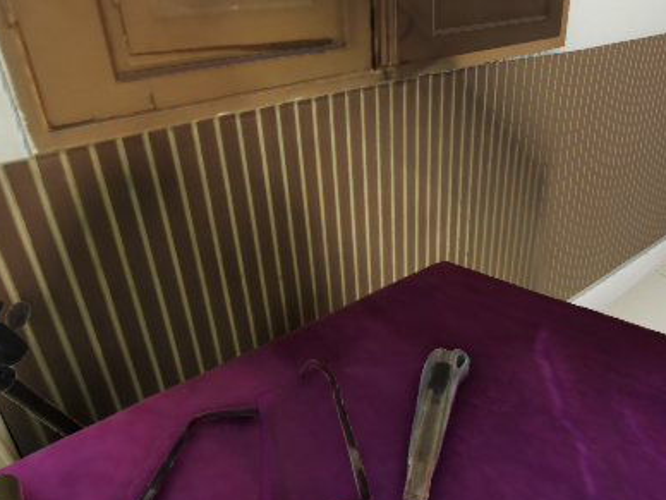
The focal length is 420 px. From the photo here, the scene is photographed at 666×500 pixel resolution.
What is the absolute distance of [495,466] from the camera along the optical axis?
239 mm

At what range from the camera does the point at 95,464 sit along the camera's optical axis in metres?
0.230

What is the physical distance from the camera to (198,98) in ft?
1.826

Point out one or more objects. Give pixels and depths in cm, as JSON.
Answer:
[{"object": "utility knife", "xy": [440, 368], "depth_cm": 29.2}]

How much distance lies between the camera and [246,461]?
0.237 m

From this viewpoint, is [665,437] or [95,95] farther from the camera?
[95,95]

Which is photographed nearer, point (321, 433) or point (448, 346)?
point (321, 433)

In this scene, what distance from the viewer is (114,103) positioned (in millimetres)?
486

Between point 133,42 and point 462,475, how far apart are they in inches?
21.71

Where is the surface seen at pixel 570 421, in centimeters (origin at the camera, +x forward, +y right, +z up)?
(26.8, 12.8, -9.7)

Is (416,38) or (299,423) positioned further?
(416,38)

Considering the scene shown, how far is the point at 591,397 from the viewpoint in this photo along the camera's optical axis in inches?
11.24

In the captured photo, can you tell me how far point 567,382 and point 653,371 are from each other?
5.3 cm

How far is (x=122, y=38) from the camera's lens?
480 mm

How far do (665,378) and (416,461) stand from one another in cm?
17.4

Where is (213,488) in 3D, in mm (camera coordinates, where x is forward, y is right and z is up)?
(220, -67, -130)

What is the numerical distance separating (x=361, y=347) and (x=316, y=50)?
1.695 feet

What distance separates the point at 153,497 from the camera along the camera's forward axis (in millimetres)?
209
